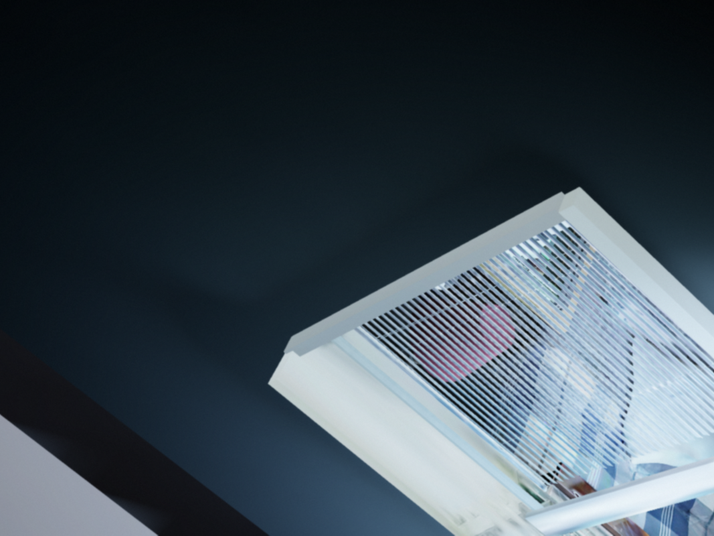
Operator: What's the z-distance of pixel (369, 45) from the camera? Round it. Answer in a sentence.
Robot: It's roughly 2.6 m from the lens.
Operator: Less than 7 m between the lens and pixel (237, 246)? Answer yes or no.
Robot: Yes
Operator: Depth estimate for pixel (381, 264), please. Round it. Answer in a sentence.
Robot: Its depth is about 3.0 m.
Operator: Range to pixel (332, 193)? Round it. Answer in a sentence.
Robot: That's 2.9 m.
